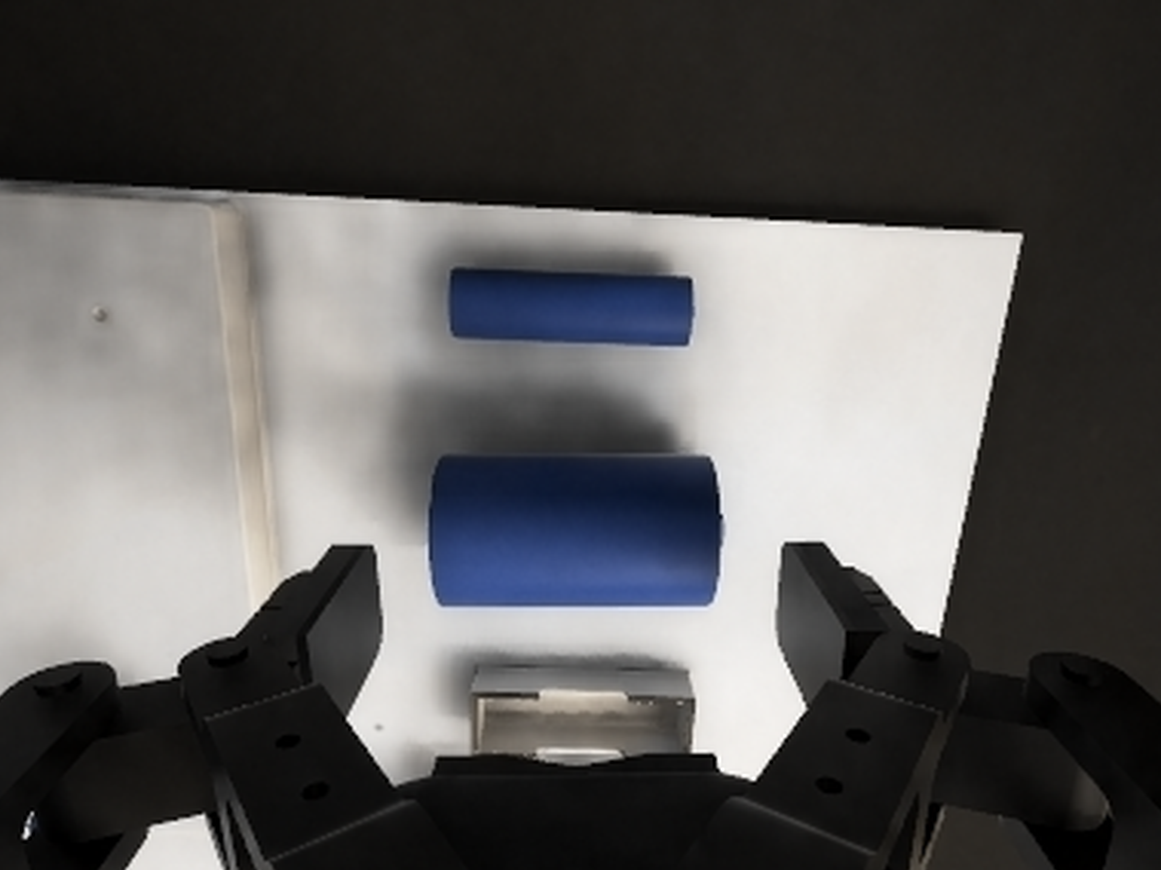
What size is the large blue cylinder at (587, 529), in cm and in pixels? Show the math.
Physical size ≈ 5.8 cm
Edges: (428, 529), (726, 529)
Size in the image = 726 - 428 = 298 px
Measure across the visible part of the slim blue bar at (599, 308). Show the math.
Physical size ≈ 5.0 cm
Edges: (447, 302), (694, 312)
Size in the image = sqrt((694 - 447)^2 + (312 - 302)^2) = 247 px
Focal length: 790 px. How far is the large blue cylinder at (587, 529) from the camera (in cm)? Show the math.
Distance = focal length * physical size / size in the image = 790 * 5.8 / 298 = 15.4 cm
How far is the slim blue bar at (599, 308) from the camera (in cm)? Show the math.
Distance = focal length * physical size / size in the image = 790 * 5.0 / 247 = 16.0 cm
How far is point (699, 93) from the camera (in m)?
0.167
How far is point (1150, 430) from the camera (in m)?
0.193
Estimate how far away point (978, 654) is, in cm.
21.2
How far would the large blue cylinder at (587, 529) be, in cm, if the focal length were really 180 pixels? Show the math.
Distance = focal length * physical size / size in the image = 180 * 5.8 / 298 = 3.5 cm
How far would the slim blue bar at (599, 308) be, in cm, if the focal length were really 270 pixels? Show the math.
Distance = focal length * physical size / size in the image = 270 * 5.0 / 247 = 5.5 cm
